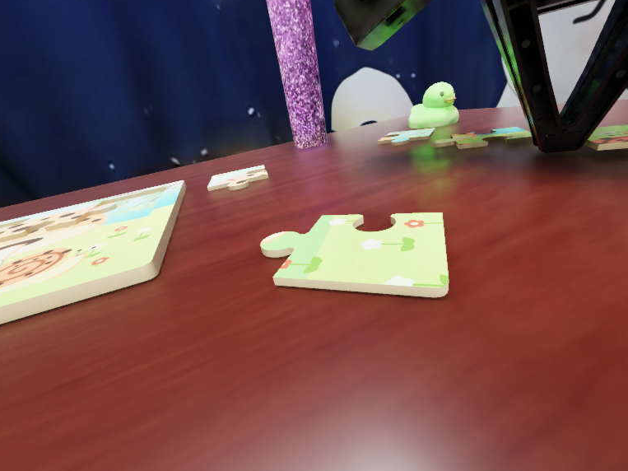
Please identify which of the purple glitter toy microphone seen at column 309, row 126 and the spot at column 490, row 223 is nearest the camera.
spot at column 490, row 223
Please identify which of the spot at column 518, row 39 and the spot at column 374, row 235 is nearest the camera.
spot at column 374, row 235
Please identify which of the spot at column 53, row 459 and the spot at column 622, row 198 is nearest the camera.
spot at column 53, row 459
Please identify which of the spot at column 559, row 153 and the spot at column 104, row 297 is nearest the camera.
spot at column 104, row 297
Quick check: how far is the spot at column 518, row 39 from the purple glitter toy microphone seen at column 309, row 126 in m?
0.18
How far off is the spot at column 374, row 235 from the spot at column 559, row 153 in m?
0.12
